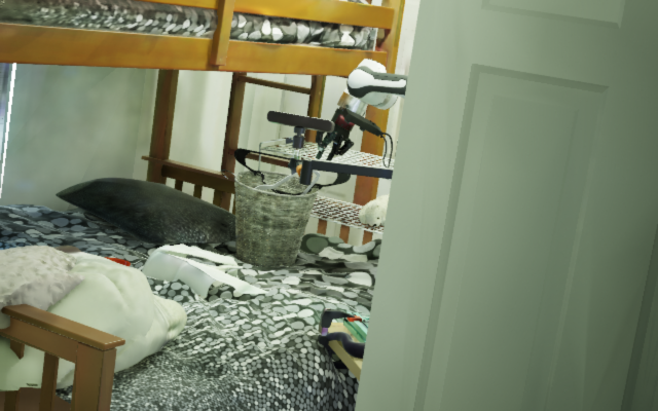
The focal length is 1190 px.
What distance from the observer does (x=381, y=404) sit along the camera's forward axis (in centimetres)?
209.5

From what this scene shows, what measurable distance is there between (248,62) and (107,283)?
1091mm

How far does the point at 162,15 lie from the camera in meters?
3.15

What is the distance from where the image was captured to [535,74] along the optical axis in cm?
190.9

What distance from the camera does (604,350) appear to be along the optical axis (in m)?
1.88

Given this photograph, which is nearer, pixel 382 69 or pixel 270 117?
pixel 270 117

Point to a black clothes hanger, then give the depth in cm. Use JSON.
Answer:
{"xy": [240, 157], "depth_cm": 398.9}

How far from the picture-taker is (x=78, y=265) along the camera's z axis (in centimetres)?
271.8

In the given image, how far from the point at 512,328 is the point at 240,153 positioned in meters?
2.15

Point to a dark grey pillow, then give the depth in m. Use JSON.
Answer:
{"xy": [158, 211], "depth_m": 3.921}

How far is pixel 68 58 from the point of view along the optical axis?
2906mm

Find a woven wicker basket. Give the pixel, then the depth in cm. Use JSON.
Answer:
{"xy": [304, 204], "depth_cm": 381.7}

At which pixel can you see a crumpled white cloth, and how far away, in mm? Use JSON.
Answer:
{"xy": [165, 258], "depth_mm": 3410}

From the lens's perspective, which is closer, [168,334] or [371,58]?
[168,334]

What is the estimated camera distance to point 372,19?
4107 millimetres

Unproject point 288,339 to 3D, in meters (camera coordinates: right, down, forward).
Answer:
(-0.108, 0.356, 3.152)

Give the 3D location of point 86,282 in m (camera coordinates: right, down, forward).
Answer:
(-0.541, 0.171, 2.657)

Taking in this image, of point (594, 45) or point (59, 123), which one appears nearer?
point (594, 45)

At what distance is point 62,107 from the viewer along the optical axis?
446.3 centimetres

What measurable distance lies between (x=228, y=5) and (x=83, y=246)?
0.91 m

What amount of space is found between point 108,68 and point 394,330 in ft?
9.32
